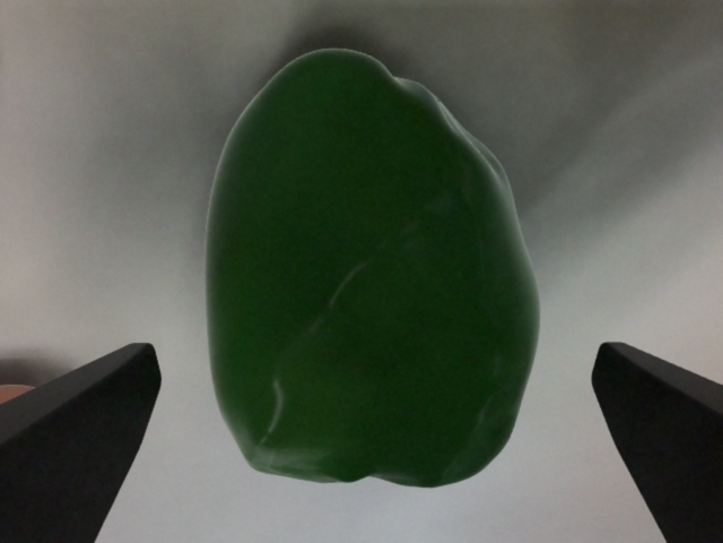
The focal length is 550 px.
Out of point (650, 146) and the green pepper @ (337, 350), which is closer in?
It's the green pepper @ (337, 350).
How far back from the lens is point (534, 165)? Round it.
16 centimetres from the camera.
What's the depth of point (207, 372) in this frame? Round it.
Roughly 20 centimetres.
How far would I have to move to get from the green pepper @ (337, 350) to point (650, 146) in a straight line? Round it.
About 12 centimetres.
